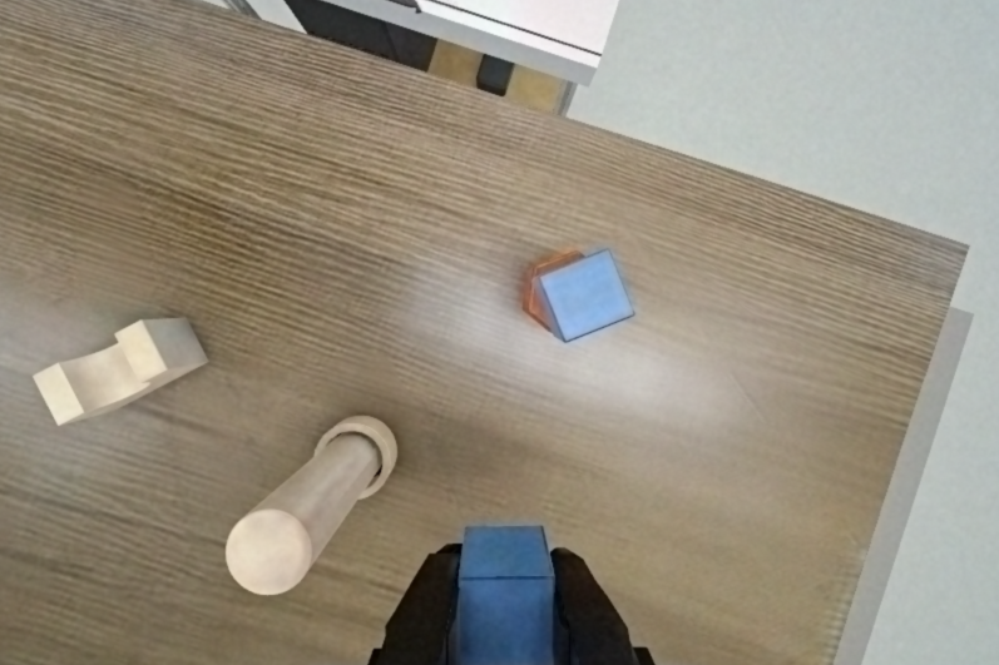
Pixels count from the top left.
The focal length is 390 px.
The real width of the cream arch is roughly 0.03 m.
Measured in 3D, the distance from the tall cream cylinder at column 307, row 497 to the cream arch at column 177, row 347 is 0.12 m.
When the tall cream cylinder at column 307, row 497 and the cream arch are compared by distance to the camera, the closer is the tall cream cylinder.
